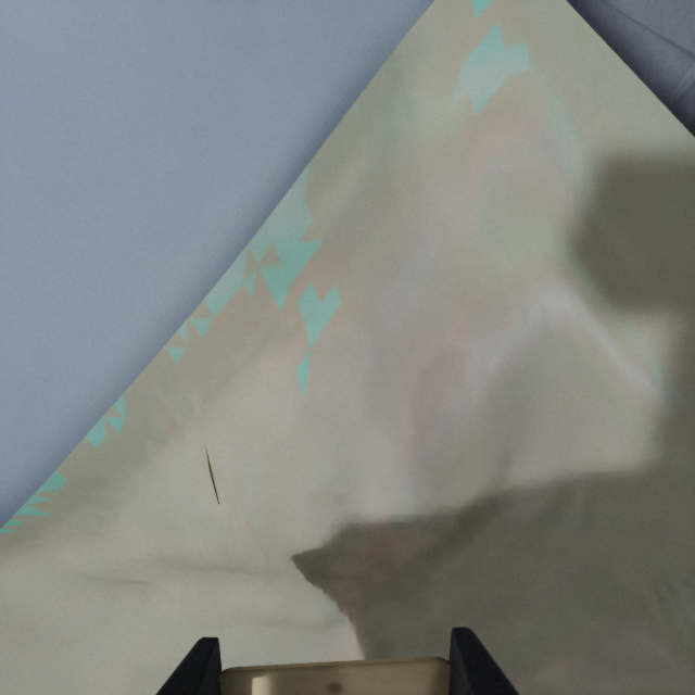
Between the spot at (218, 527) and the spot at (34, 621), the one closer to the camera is the spot at (218, 527).
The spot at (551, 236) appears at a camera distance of 6.1 inches.
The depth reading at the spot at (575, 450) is 6.7 inches.
